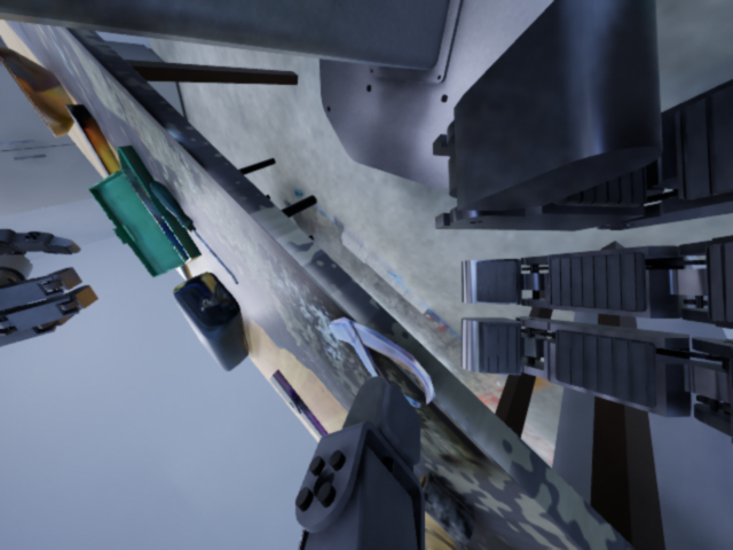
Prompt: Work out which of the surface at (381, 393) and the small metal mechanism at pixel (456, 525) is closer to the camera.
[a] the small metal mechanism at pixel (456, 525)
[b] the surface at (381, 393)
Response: b

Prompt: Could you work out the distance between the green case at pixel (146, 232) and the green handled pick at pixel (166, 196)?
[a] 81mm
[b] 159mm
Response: b

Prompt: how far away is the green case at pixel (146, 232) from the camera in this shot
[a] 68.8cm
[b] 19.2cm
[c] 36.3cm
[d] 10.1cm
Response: c

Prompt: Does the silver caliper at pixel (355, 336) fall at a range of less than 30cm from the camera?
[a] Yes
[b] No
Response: a

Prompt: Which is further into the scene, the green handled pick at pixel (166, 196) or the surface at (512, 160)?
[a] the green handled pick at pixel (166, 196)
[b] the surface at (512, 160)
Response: a

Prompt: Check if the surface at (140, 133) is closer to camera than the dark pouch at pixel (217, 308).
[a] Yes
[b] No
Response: a

